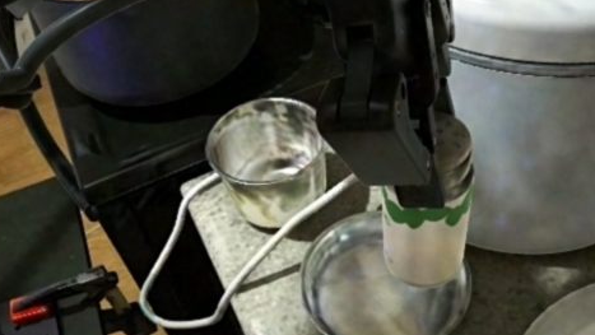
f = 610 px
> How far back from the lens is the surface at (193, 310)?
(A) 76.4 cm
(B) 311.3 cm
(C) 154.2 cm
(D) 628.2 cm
(A) 76.4 cm
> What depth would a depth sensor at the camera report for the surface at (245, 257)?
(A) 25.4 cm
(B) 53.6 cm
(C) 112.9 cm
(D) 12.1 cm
(B) 53.6 cm
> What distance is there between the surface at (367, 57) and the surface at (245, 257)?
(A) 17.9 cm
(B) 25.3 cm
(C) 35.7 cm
(C) 35.7 cm
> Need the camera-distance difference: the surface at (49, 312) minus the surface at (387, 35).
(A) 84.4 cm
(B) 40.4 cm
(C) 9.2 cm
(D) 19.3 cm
(B) 40.4 cm
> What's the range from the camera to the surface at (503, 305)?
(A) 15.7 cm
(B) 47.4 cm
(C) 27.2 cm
(B) 47.4 cm
